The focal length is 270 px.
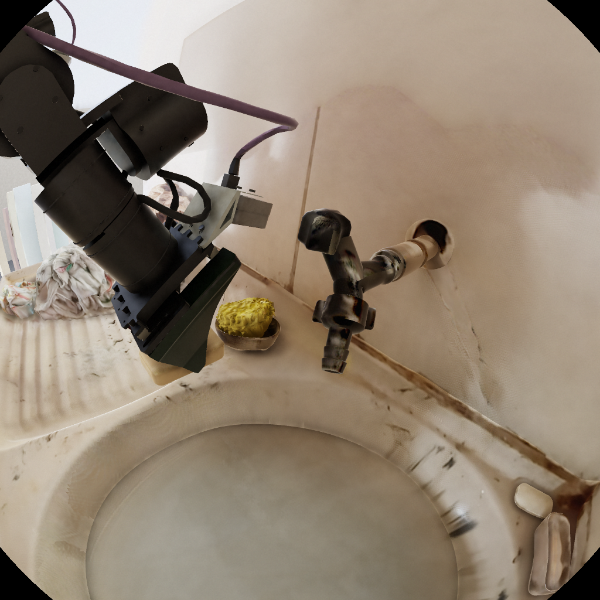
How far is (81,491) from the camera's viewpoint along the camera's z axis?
0.524 feet

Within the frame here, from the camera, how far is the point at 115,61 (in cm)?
6.2

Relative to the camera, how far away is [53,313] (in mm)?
352

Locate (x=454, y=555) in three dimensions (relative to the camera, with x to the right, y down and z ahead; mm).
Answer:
(186, 307, 175)

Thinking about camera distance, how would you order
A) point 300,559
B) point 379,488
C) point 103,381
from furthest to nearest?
point 103,381 → point 379,488 → point 300,559

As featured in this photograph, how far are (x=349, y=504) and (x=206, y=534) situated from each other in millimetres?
165

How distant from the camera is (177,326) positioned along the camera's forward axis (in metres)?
0.179

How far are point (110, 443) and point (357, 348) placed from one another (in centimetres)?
32.8

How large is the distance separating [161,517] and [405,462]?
0.997 ft

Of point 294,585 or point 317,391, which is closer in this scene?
point 294,585

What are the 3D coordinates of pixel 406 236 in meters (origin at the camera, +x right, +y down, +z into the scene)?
(0.113, -0.068, 0.265)

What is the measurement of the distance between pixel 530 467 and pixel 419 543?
0.161m

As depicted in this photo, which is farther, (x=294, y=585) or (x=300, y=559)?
(x=300, y=559)

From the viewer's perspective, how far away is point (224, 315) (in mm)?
344

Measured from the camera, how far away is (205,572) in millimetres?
153

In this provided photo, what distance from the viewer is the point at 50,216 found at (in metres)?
0.108

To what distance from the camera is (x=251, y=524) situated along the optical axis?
212 millimetres

